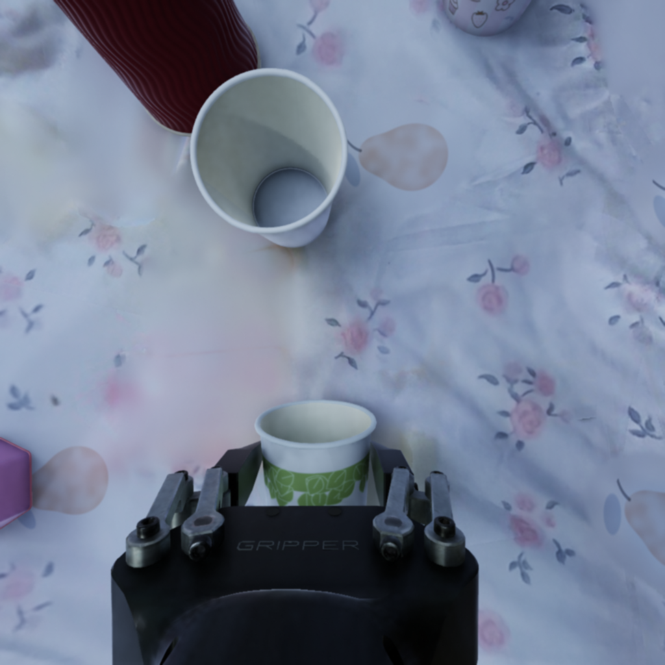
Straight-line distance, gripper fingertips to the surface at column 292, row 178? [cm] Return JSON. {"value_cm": 17.1}
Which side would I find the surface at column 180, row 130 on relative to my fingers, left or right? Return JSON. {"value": "left"}
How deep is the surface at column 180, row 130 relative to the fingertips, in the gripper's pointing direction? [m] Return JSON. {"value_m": 0.022}
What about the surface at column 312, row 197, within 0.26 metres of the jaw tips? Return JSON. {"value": true}
